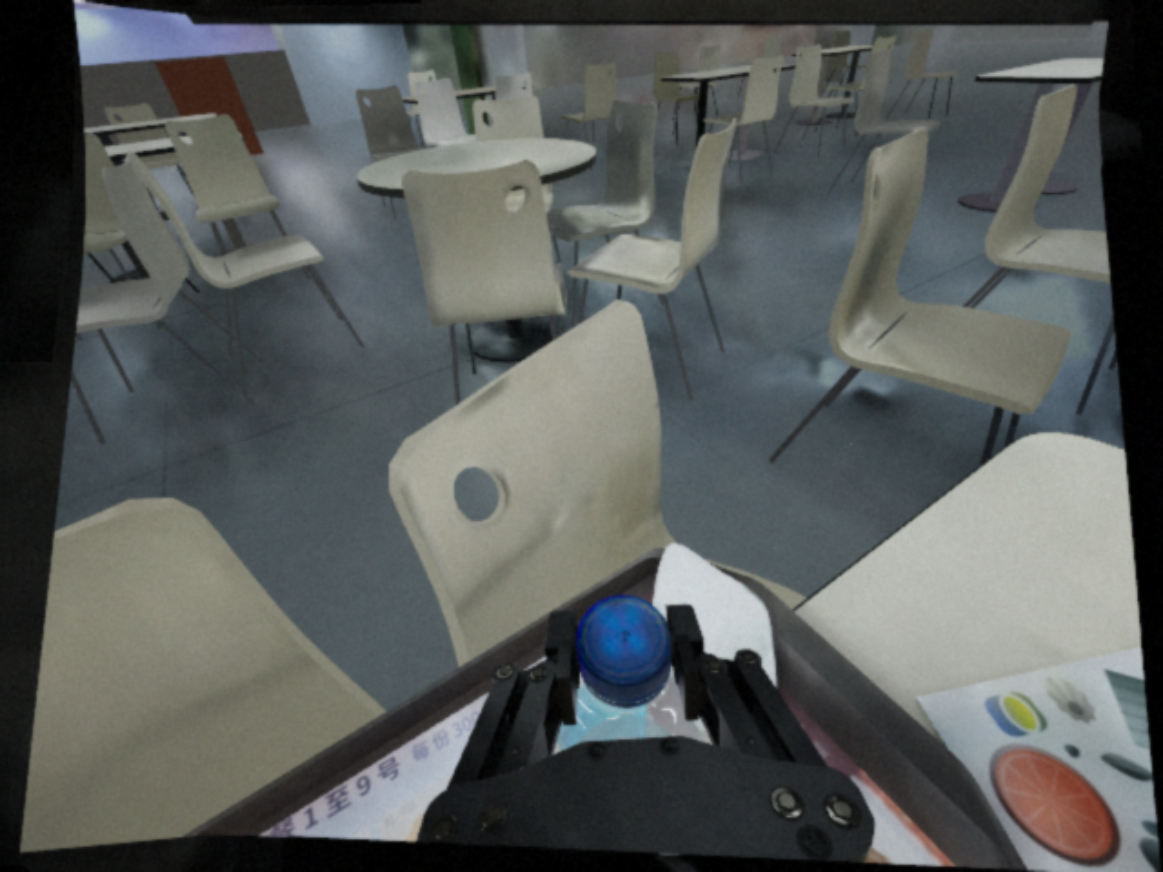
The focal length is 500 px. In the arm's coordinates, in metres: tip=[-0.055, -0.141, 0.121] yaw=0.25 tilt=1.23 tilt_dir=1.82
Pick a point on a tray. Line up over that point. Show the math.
Tray: at (940, 785)
Spot straight below the gripper: (625, 766)
Offset right in the image ≈ 0.176 m
Offset up in the image ≈ -0.002 m
Image right, in the arm's axes = (cos(yaw), sin(yaw)) = (cos(0.25), sin(0.25)) = (0.969, 0.247)
Image up, in the arm's axes = (-sin(yaw), cos(yaw)) = (-0.247, 0.969)
Move = offset right * image right + offset up * image up = 0.176 * (0.969, 0.247) + (-0.002) * (-0.247, 0.969) = (0.171, 0.042) m
Target = tip + move = (-0.055, -0.141) + (0.171, 0.042) = (0.116, -0.099) m
Length of the move = sqrt(0.171^2 + 0.042^2) = 0.176 m
Lined up to begin with (within 0.02 m)? 0.176 >= 0.02, so no
